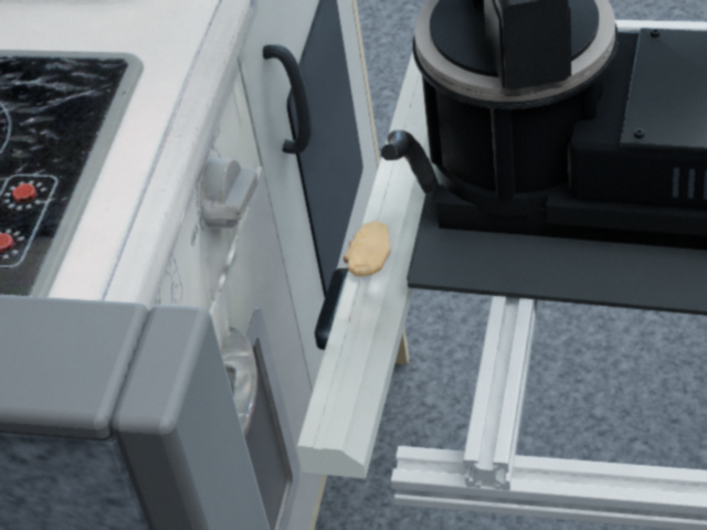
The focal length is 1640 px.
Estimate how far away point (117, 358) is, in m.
0.443
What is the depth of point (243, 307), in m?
1.020
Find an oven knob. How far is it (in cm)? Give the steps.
Pixel: (224, 173)
Edge pixels: (229, 159), (229, 228)
Size in pixels = 228 - 159 = 69 px
True size ≈ 4.0 cm
Depth = focal length × true size / size in pixels = 1640 × 4.0 / 69 = 95.1 cm
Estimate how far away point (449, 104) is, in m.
0.764
